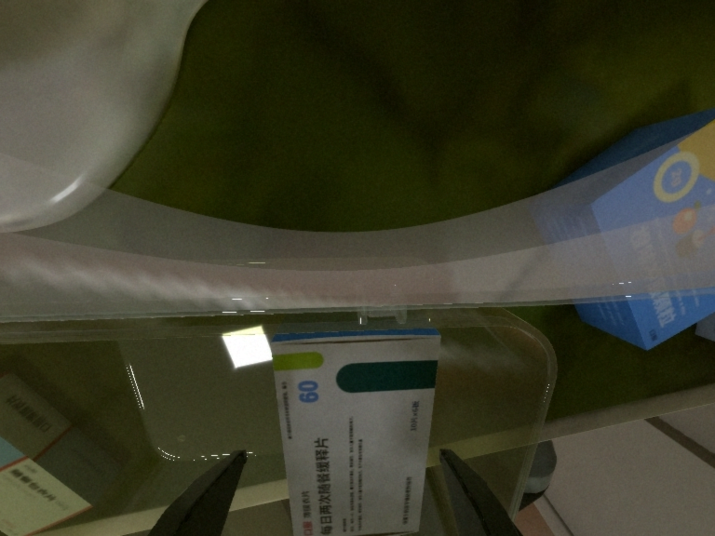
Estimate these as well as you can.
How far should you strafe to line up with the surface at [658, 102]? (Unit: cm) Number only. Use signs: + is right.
+19.1
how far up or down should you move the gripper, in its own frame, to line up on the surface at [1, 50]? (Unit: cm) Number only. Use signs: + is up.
+17.2
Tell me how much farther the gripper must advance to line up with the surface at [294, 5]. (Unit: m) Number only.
0.050
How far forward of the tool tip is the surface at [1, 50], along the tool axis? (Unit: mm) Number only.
32
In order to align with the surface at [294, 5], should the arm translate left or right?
left
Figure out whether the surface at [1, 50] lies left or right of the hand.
left
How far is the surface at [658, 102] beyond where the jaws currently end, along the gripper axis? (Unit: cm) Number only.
6.8
